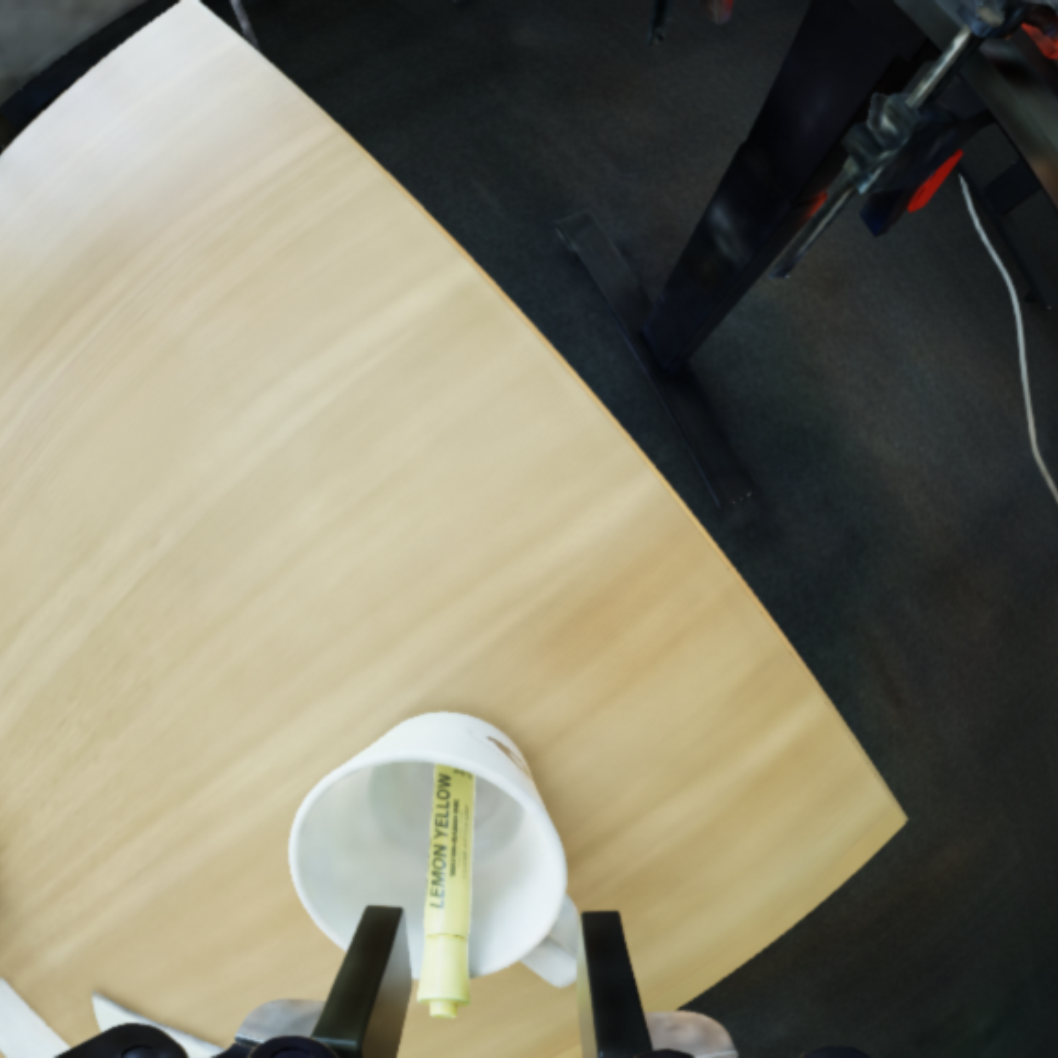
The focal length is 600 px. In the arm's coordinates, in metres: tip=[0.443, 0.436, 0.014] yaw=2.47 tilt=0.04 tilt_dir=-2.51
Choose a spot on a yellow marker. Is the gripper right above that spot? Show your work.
Yellow marker: pixel (447, 836)
Where the gripper would land: (500, 787)
Gap right in the image ≈ -0.022 m
Gap up in the image ≈ -0.035 m
Image right, in the arm's axes = (cos(yaw), sin(yaw)) = (cos(2.47), sin(2.47)) = (-0.783, 0.622)
Image up, in the arm's axes = (-sin(yaw), cos(yaw)) = (-0.622, -0.783)
Move = gap right × image right + gap up × image up = -0.022 × (-0.783, 0.622) + (-0.035) × (-0.622, -0.783) = (0.039, 0.014) m
Target = tip + move = (0.443, 0.436) + (0.039, 0.014) = (0.482, 0.450) m
Length of the move = √(0.039² + 0.014²) = 0.041 m
Lined up (within 0.02 m)? 0.041 ≥ 0.02, so no
